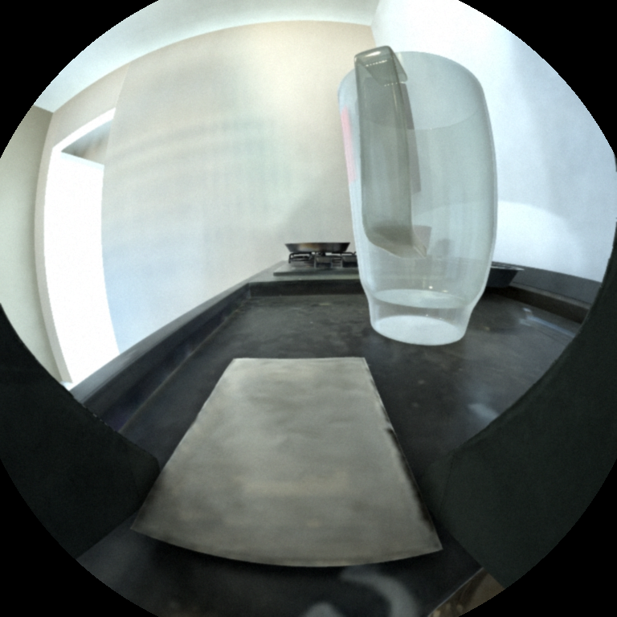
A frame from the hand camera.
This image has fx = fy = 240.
1. Roughly how much farther back than the flat rectangular sponge located at [321, 487] is the dark pan located at [298, 246], in mm? Answer in JSON.
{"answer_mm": 570}
2. Range to pixel [253, 433], in mm? Answer in JSON.
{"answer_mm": 73}
3. Is the camera more than 200 mm away from the clear jug located at [434, 170]? Answer in JSON.
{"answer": false}
